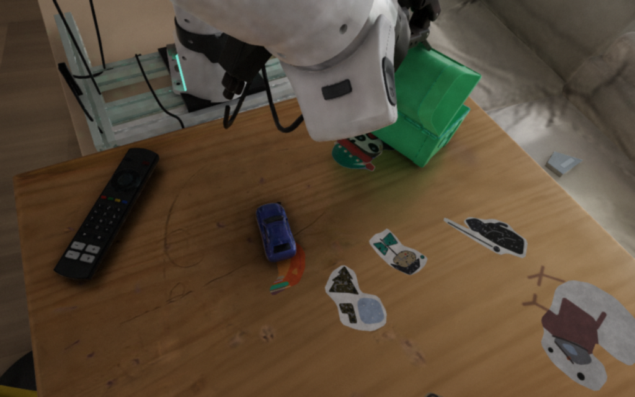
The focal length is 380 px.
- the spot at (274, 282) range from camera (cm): 39.1
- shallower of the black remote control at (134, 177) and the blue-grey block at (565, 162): black remote control
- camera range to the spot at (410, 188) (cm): 47.5
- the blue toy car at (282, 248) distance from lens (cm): 39.1
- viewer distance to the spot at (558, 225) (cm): 46.2
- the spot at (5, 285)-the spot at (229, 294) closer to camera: spot at (229, 294)
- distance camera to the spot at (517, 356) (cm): 36.9
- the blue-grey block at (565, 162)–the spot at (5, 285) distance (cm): 188.3
